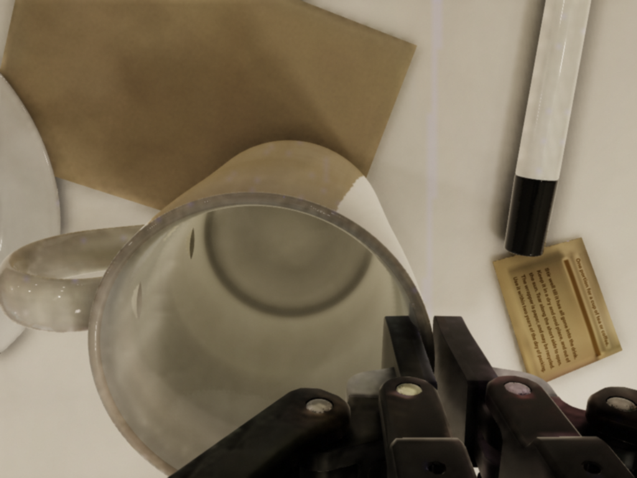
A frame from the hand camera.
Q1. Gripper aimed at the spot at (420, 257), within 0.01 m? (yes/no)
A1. No

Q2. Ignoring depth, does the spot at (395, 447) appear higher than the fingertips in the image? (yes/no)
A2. No.

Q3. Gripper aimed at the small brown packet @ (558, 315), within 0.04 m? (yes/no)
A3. No

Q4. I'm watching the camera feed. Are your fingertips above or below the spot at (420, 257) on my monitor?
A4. In the shot, the fingertips are below the spot at (420, 257).

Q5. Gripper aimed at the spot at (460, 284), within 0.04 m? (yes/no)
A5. No

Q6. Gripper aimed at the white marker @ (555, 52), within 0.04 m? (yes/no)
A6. No

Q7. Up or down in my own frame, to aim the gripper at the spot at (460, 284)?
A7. In the gripper's frame, the vertical direction toward the spot at (460, 284) is down.

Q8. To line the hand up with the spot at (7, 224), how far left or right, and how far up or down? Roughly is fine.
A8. Jog 0.17 m left and 0.00 m up.

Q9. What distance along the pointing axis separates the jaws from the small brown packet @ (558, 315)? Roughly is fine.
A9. Approx. 0.12 m.

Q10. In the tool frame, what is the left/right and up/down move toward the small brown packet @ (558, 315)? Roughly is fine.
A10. It's 0.09 m right and 0.04 m down in the gripper's frame.

